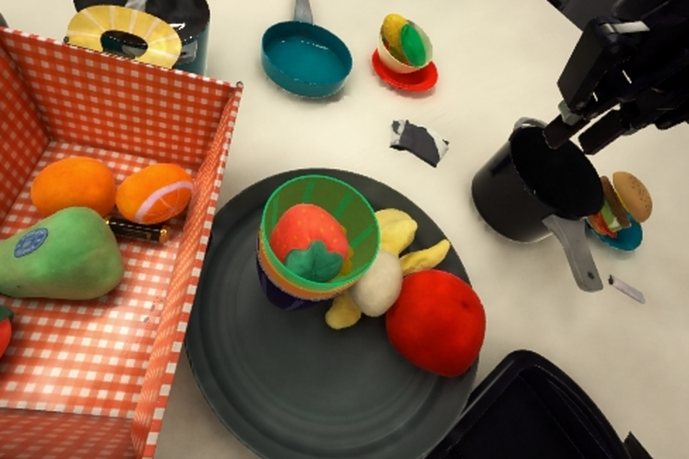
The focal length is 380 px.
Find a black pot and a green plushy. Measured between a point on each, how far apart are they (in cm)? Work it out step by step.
Black pot: at (562, 190), depth ≈ 45.7 cm
Green plushy: at (75, 266), depth ≈ 24.8 cm
Gap in the image plane ≈ 44.6 cm
Depth gap = 45.7 - 24.8 = 20.9 cm
Distance = √(gap in the image plane² + depth gap²) = √(44.6² + 20.9²) = 49.3 cm
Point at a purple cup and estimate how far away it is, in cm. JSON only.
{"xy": [282, 296], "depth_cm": 26.0}
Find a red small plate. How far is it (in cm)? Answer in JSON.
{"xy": [424, 78], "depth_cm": 54.1}
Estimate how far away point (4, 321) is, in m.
0.243
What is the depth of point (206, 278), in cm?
31.5
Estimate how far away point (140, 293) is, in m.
0.297
